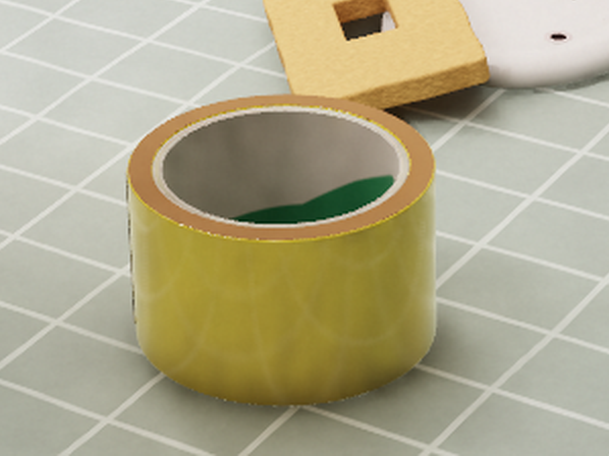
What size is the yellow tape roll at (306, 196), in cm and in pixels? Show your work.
Real size ≈ 9.7 cm
Edge pixels: (130, 250), (435, 250)
Apparent size = 435 - 130 = 305 px
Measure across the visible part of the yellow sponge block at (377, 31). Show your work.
Real size ≈ 7.4 cm
Edge pixels: (279, 58), (464, 9)
Apparent size = √((464 - 279)² + (58 - 9)²) = 191 px
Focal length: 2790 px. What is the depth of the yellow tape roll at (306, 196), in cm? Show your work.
Distance from the camera = focal length · real size / apparent size = 2790 · 9.7 / 305 = 88.7 cm
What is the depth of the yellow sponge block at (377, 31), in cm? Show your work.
Distance from the camera = focal length · real size / apparent size = 2790 · 7.4 / 191 = 108.1 cm
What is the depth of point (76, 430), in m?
0.881
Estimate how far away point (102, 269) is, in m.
0.970
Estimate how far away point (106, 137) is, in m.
1.058
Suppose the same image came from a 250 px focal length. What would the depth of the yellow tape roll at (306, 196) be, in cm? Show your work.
Distance from the camera = focal length · real size / apparent size = 250 · 9.7 / 305 = 8.0 cm
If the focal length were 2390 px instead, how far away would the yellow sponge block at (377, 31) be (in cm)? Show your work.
Distance from the camera = focal length · real size / apparent size = 2390 · 7.4 / 191 = 92.6 cm
